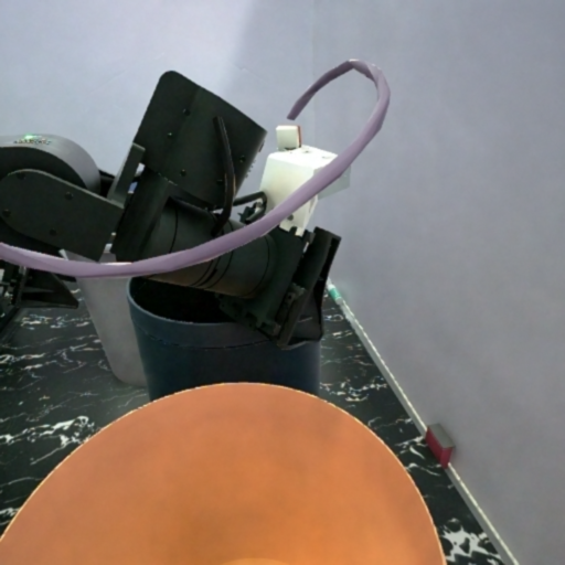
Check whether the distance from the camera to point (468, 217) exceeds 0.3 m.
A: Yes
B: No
A
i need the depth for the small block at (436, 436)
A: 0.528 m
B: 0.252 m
A
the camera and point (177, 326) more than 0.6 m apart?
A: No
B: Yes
A
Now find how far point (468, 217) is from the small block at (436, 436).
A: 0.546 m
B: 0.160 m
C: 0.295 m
C
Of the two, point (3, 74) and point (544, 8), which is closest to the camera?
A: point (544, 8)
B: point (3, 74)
A
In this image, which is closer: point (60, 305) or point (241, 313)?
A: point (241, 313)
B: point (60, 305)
A
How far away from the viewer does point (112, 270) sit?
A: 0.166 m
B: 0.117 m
A
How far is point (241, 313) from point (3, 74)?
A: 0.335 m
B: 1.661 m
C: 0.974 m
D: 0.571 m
C
